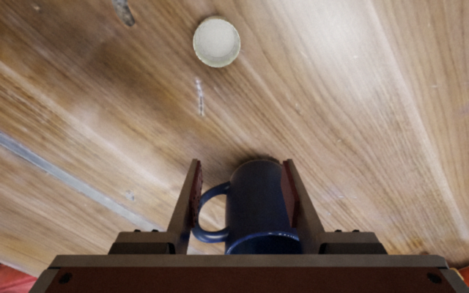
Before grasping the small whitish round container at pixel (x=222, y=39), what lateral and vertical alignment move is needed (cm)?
Shift 1.6 cm left and 7.7 cm up.
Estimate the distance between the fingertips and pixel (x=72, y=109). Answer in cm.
Around 19.5 cm to pixel (x=72, y=109).
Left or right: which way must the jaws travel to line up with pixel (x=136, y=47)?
Left!
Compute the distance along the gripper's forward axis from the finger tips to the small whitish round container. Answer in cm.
Something like 8.8 cm.
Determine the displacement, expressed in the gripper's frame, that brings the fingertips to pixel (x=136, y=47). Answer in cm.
The gripper should go 9.1 cm left, 7.1 cm up and 9.0 cm forward.
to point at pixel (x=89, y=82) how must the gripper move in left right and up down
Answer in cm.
Approximately 14.3 cm left and 3.8 cm up.
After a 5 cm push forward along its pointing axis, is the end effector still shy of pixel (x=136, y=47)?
Yes.
